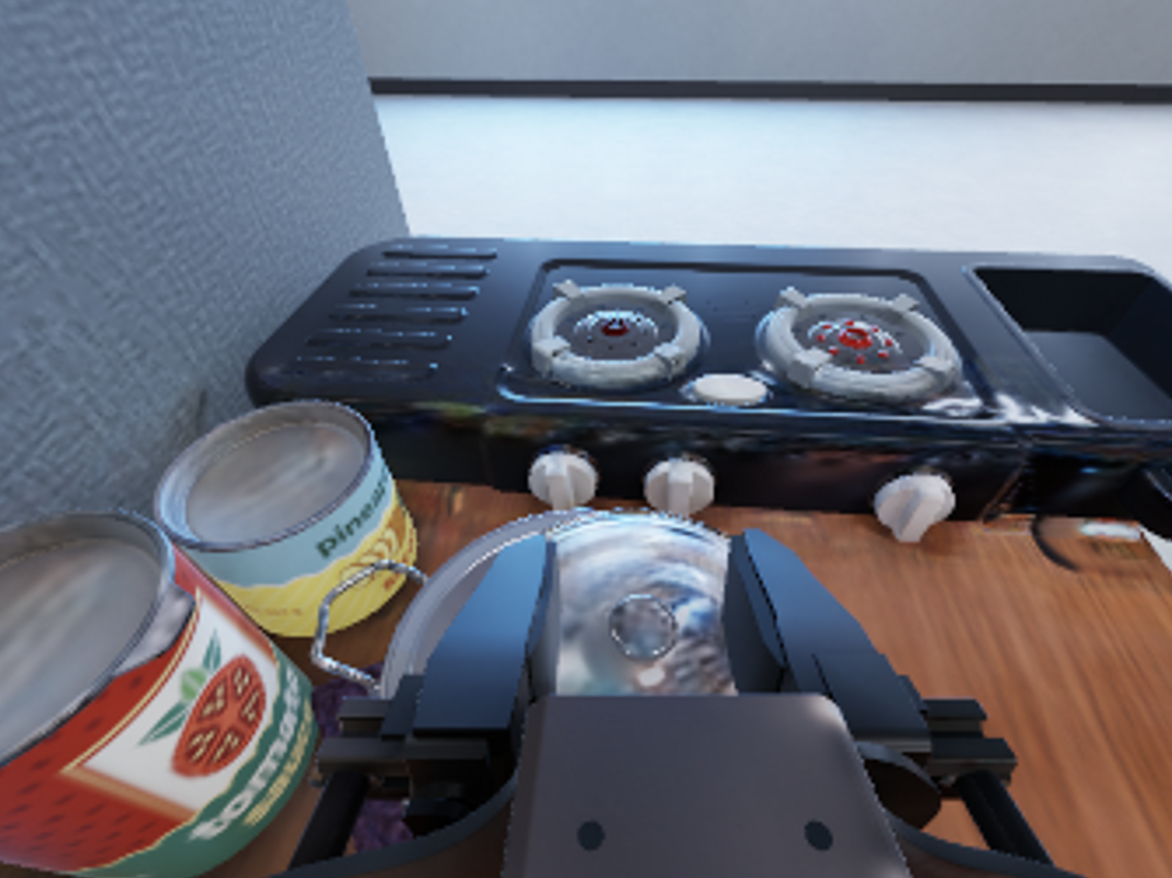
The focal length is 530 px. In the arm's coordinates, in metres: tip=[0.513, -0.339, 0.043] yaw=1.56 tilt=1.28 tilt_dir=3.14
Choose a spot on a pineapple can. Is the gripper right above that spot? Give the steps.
Pineapple can: at (292, 494)
Spot straight below the gripper: (639, 598)
Offset right in the picture: about -0.113 m
Offset up in the picture: about 0.050 m
Picture right, in the arm's axes = (cos(yaw), sin(yaw)) = (cos(1.56), sin(1.56)) = (0.011, 1.000)
Picture up, in the arm's axes = (-sin(yaw), cos(yaw)) = (-1.000, 0.011)
Move = offset right * picture right + offset up * picture up = -0.113 * (0.011, 1.000) + 0.050 * (-1.000, 0.011) = (-0.051, -0.112) m
New position = tip + move = (0.513, -0.339) + (-0.051, -0.112) = (0.462, -0.451) m
Length of the move = sqrt((-0.051)^2 + (-0.112)^2) = 0.123 m
Lined up (within 0.02 m)? 0.123 >= 0.02, so no
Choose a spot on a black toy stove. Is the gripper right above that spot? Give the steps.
Black toy stove: at (495, 355)
Spot straight below the gripper: (639, 598)
Offset right in the picture: about -0.061 m
Offset up in the picture: about 0.139 m
Picture right, in the arm's axes = (cos(yaw), sin(yaw)) = (cos(1.56), sin(1.56)) = (0.011, 1.000)
Picture up, in the arm's axes = (-sin(yaw), cos(yaw)) = (-1.000, 0.011)
Move = offset right * picture right + offset up * picture up = -0.061 * (0.011, 1.000) + 0.139 * (-1.000, 0.011) = (-0.140, -0.059) m
New position = tip + move = (0.513, -0.339) + (-0.140, -0.059) = (0.373, -0.398) m
Length of the move = sqrt((-0.140)^2 + (-0.059)^2) = 0.152 m
Lined up (within 0.02 m)? 0.152 >= 0.02, so no
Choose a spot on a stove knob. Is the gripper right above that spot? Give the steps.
Stove knob: at (551, 470)
Spot straight below the gripper: (639, 598)
Offset right in the picture: about -0.031 m
Offset up in the picture: about 0.078 m
Picture right, in the arm's axes = (cos(yaw), sin(yaw)) = (cos(1.56), sin(1.56)) = (0.011, 1.000)
Picture up, in the arm's axes = (-sin(yaw), cos(yaw)) = (-1.000, 0.011)
Move = offset right * picture right + offset up * picture up = -0.031 * (0.011, 1.000) + 0.078 * (-1.000, 0.011) = (-0.078, -0.030) m
New position = tip + move = (0.513, -0.339) + (-0.078, -0.030) = (0.435, -0.369) m
Length of the move = sqrt((-0.078)^2 + (-0.030)^2) = 0.084 m
Lined up (within 0.02 m)? 0.084 >= 0.02, so no
